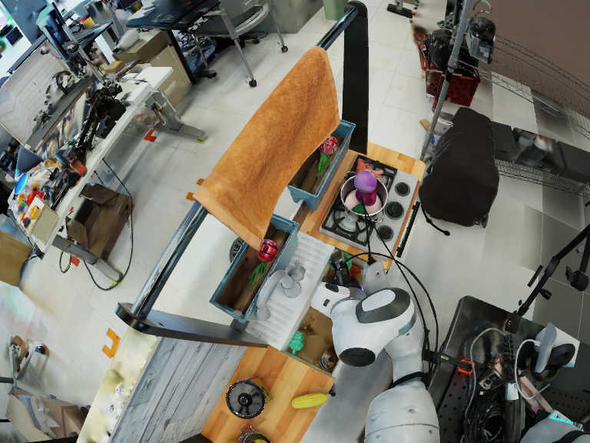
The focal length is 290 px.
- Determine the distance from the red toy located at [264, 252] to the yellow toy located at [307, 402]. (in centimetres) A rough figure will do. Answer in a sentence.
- The estimated distance from the yellow toy located at [307, 402] to the red toy located at [264, 252] is 39 cm.
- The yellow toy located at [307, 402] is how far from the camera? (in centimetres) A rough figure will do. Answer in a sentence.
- From where the picture was taken, the yellow toy located at [307, 402] is about 61 cm away.
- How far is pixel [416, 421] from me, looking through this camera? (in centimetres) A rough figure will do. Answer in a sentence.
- Measured from the camera, pixel [416, 421] is 29 cm away.
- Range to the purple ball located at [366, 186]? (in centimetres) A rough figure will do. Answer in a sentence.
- In this image, the depth of the purple ball located at [366, 186] is roughly 74 cm.
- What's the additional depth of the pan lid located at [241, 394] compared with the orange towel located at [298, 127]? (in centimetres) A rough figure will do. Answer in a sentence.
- The depth offset of the pan lid located at [241, 394] relative to the orange towel located at [298, 127] is 17 cm.
